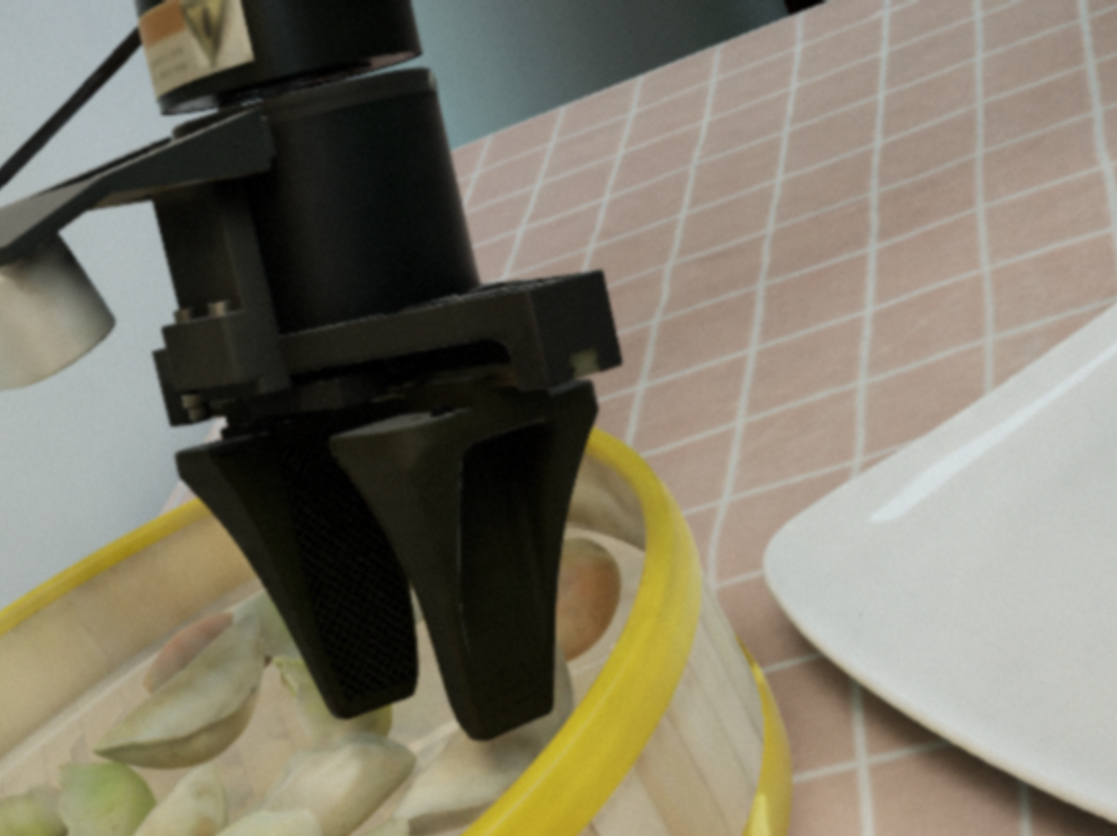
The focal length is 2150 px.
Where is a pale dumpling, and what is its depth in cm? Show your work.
Pixel: (231, 690)
Edge pixels: (171, 680), (229, 747)
Span in pixels = sqrt((229 - 171)**2 + (747 - 680)**2) = 89 px
Physical span ~ 2.4 cm
Depth = focal length * physical span / span in pixels = 2150 * 2.4 / 89 = 58.0 cm
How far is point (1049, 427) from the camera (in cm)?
55.4
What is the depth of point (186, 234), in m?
0.44
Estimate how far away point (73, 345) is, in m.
0.41
